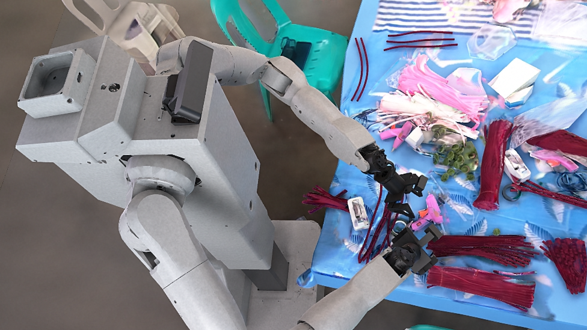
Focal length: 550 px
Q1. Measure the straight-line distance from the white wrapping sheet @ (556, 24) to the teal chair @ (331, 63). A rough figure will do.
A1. 1.0 m.

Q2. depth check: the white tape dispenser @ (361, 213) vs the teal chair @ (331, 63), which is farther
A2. The teal chair.

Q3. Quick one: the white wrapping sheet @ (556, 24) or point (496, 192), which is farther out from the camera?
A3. The white wrapping sheet @ (556, 24).

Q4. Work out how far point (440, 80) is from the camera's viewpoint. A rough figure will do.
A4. 1.9 m.

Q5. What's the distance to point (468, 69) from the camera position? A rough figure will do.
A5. 2.0 m.

